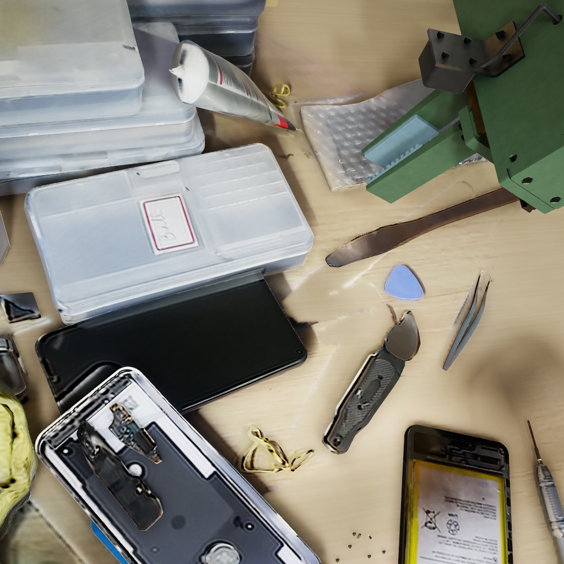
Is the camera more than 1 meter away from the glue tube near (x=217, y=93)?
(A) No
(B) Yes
(A)
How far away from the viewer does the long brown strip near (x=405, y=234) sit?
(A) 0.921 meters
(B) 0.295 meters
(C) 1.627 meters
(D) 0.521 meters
(D)
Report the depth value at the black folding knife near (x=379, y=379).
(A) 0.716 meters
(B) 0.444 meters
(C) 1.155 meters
(B)
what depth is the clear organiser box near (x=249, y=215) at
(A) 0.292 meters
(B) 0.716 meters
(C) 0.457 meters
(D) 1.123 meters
(C)
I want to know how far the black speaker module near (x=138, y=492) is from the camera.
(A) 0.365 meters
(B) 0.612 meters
(A)
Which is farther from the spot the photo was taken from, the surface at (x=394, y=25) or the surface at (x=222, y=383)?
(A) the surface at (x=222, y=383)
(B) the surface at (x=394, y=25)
(B)
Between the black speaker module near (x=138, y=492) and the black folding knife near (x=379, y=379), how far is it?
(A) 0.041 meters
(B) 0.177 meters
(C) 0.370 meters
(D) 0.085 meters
(B)
